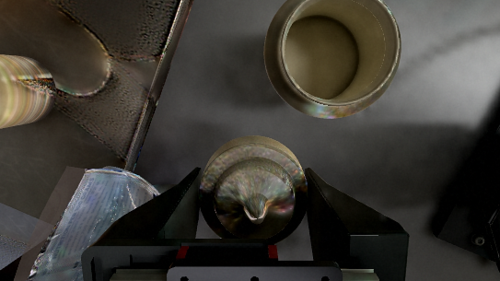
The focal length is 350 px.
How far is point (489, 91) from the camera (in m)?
0.361
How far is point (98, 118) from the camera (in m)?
0.383
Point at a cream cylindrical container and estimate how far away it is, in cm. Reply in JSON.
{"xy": [331, 25], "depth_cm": 27.3}
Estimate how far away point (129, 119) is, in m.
0.380
